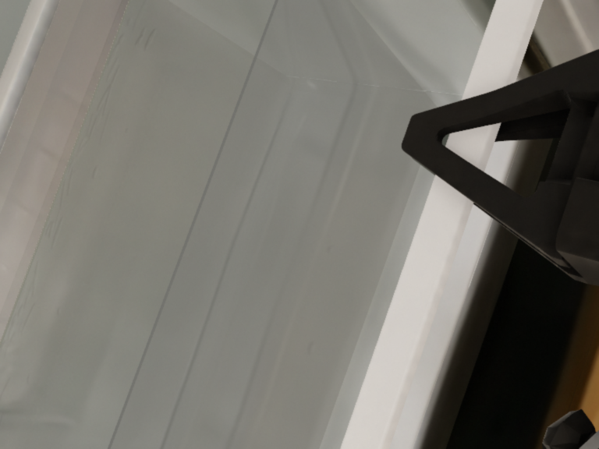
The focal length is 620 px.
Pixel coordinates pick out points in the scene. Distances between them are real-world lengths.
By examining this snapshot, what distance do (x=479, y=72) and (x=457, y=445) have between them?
42.8 cm

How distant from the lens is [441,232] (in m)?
0.23

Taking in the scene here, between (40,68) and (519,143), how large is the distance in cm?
44.8

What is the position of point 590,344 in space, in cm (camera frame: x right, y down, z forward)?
(26.2, 10.9, 56.3)

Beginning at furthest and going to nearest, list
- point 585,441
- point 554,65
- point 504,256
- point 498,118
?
point 504,256 → point 554,65 → point 498,118 → point 585,441

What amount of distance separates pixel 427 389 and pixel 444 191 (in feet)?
1.10

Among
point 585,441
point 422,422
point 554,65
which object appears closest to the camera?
point 585,441

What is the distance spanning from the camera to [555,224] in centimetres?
18.3

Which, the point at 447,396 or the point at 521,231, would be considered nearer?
the point at 521,231

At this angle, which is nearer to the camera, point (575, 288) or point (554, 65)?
point (554, 65)

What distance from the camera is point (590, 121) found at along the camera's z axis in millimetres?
192

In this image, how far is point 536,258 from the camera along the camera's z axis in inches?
22.60

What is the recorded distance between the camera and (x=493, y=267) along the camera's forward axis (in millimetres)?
554

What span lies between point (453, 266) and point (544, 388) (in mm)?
146

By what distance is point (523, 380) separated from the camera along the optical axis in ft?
1.86

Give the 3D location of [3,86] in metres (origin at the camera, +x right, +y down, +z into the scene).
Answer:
(-0.145, -0.068, 0.307)

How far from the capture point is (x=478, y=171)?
0.21 meters

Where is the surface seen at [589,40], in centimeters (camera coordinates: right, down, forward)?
(17.3, -11.0, 37.2)

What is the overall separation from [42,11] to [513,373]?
0.48 metres

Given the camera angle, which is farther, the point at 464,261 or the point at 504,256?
the point at 504,256

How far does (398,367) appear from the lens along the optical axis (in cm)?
22.2

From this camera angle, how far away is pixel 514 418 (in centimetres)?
56.3

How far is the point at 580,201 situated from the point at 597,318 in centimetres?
45.4
